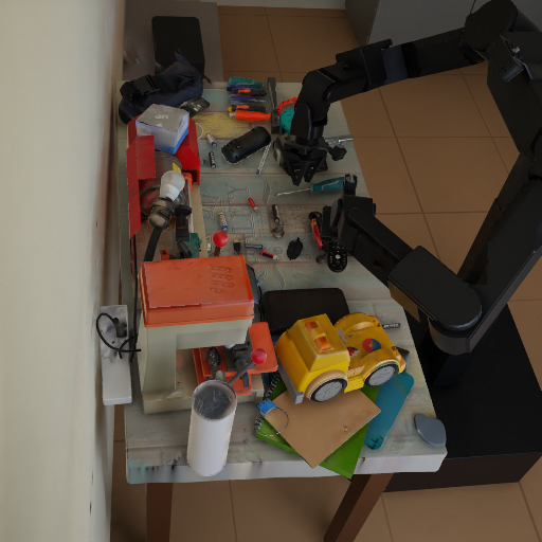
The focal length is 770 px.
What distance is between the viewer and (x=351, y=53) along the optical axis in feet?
6.00

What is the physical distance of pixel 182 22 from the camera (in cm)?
303.0

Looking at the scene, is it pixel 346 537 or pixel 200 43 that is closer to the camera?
pixel 346 537

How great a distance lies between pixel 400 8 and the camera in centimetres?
343.4

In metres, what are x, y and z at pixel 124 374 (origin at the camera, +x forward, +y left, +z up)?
(1.535, 0.293, -0.206)

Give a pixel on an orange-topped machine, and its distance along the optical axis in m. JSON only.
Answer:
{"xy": [168, 376], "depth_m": 1.463}

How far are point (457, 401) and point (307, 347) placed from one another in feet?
3.11

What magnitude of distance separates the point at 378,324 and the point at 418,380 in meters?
0.15

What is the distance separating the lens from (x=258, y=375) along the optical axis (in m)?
1.55

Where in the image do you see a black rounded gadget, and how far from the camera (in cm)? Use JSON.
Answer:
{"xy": [241, 145], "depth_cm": 197.4}

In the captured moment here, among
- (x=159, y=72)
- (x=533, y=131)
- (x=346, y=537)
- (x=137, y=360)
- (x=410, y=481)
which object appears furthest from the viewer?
(x=159, y=72)

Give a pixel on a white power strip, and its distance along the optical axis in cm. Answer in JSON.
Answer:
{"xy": [119, 385], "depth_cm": 151.9}

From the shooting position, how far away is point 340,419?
4.984 feet

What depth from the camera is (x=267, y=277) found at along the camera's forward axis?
69.51 inches

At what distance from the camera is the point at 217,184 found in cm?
193.3

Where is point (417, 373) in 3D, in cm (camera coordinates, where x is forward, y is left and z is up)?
(165.3, -31.6, -22.0)

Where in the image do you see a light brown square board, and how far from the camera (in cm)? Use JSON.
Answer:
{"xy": [311, 418], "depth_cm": 151.3}

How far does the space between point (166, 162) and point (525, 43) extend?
0.79 meters

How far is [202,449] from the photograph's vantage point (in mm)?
1368

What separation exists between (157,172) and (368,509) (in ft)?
3.22

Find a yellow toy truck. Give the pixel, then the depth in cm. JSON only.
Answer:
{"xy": [305, 347], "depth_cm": 148.3}

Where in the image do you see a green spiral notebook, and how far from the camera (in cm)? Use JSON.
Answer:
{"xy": [348, 451], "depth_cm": 148.9}

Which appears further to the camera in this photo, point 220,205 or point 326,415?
point 220,205
